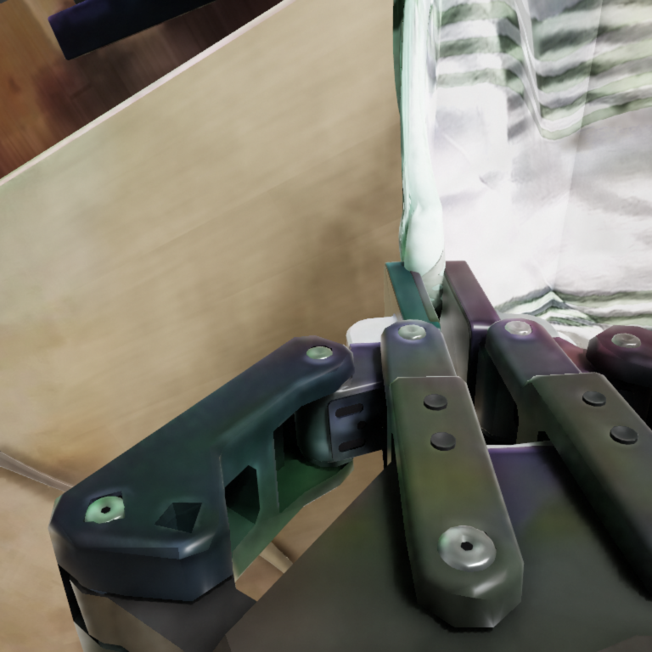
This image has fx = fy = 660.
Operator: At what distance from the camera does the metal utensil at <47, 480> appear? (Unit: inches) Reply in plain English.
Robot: 16.9in.
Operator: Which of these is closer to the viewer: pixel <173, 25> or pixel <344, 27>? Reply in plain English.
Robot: Pixel <344, 27>.
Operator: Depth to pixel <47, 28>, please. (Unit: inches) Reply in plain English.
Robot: The camera is 47.9in from pixel <47, 28>.
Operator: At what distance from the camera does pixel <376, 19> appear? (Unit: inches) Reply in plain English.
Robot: 11.0in or so.
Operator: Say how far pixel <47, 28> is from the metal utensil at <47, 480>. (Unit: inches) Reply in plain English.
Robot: Straight line: 42.4in.
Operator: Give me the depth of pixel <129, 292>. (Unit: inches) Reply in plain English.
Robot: Maybe 14.3in.
